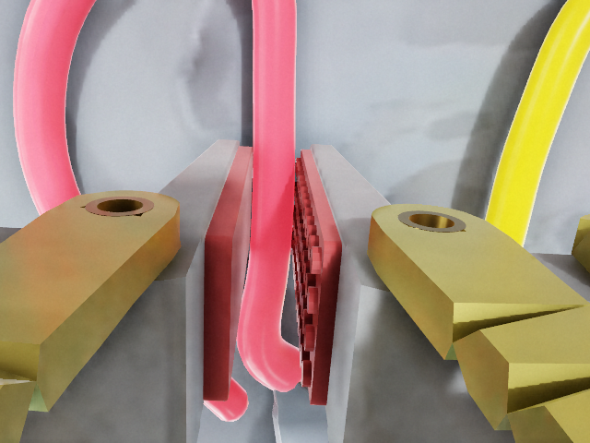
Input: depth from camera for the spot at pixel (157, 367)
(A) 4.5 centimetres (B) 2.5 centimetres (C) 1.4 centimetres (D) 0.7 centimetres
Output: A
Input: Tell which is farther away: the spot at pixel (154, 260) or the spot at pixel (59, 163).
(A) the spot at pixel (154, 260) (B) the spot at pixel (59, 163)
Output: B
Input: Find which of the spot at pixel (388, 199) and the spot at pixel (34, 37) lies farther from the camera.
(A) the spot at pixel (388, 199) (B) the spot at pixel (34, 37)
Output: A
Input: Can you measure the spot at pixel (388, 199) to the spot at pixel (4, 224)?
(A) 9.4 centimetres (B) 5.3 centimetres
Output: A
